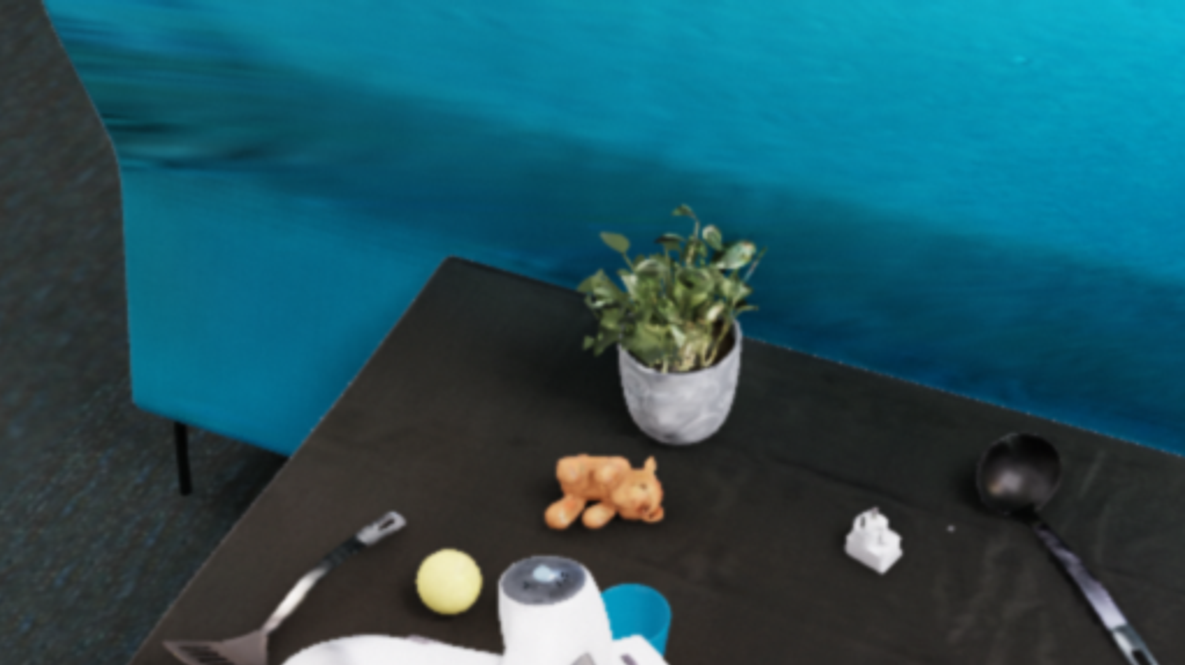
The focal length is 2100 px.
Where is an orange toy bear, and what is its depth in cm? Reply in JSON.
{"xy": [611, 485], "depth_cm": 219.0}
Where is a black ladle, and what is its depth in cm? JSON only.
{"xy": [1000, 469], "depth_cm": 218.9}
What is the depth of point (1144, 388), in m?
2.172
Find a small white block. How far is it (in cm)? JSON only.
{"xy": [882, 554], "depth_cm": 211.4}
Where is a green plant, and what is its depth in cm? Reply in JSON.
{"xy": [657, 378], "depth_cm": 218.2}
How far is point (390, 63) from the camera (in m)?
2.276
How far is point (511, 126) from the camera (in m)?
2.267
